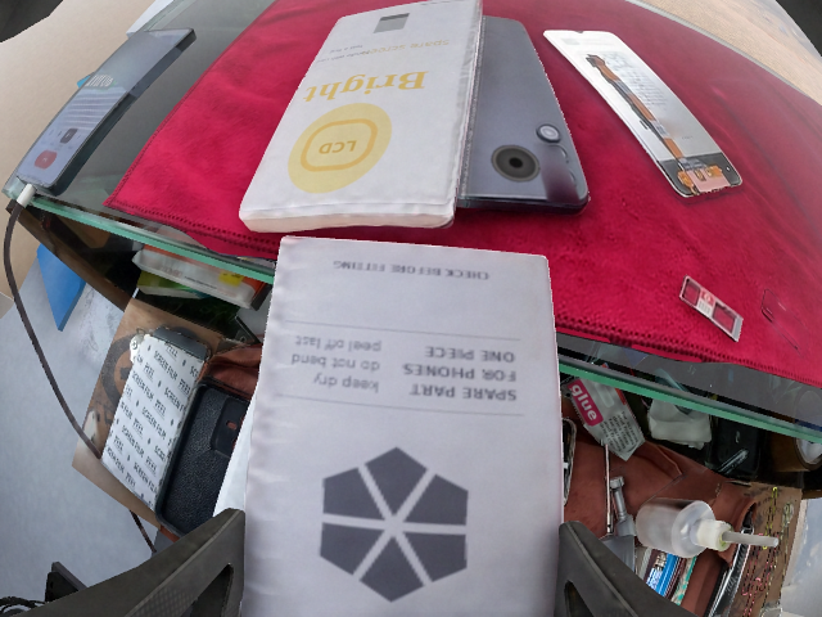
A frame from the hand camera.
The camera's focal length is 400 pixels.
With respect to the fingers, the silver sim tray at 713,304 is located on the right.
Along the gripper's own axes, the charging phone at 45,160 is offset from the fingertips by 26.8cm to the left, 11.9cm up and 14.7cm forward.
In the gripper's camera frame, the direction toward the silver sim tray at 713,304 is up.
The gripper is lined up with the white lcd box at 388,118 once it moves 1.1cm to the left and 10.6cm up.
In the gripper's camera frame, the direction toward the replacement screen at 659,120 is up.
The off-center distance of the replacement screen at 659,120 from the gripper centerline is 15.7cm to the right.
For the fingertips to be even with the white lcd box at 388,118, the arm must advance 12.5cm.
